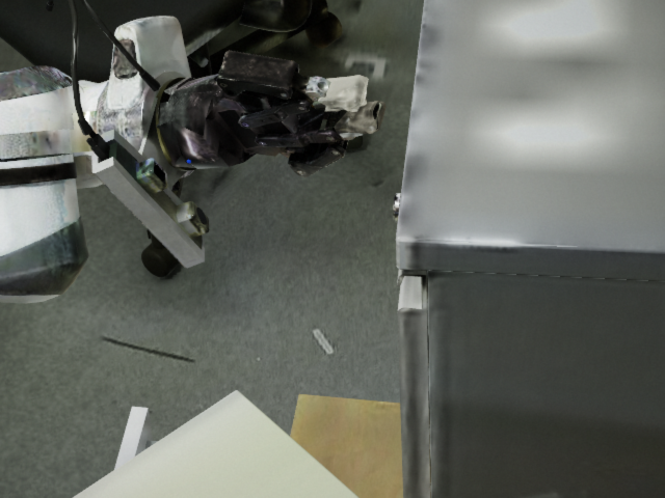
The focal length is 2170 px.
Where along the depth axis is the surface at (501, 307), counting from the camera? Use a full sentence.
The z-distance from the camera to the surface at (501, 307) is 1.47 m.
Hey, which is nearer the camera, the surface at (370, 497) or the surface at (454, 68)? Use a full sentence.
From the camera's viewpoint, the closer of the surface at (370, 497) and the surface at (454, 68) is the surface at (454, 68).
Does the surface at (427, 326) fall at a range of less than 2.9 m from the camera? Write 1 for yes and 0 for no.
1
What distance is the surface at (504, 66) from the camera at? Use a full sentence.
The camera sees the surface at (504, 66) at a depth of 1.55 m.
